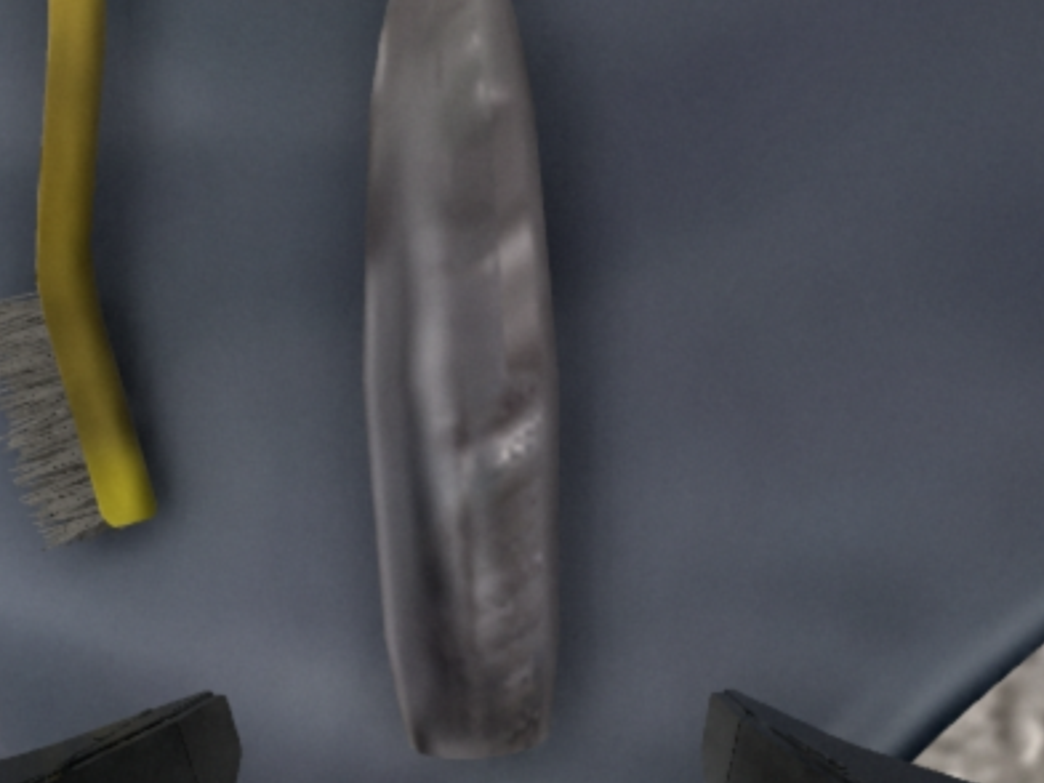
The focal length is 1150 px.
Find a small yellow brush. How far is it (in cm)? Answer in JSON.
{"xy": [59, 390], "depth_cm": 20.2}
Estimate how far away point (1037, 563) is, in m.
0.151
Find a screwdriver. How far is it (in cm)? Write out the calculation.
Location: (432, 467)
Edges: (364, 264), (548, 264)
Size in pixels = 548 − 364 = 184 px
True size ≈ 2.6 cm
Distance from the camera = focal length × true size ÷ size in pixels = 1150 × 2.6 ÷ 184 = 16.2 cm
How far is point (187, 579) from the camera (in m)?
0.213
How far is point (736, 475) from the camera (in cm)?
17.4
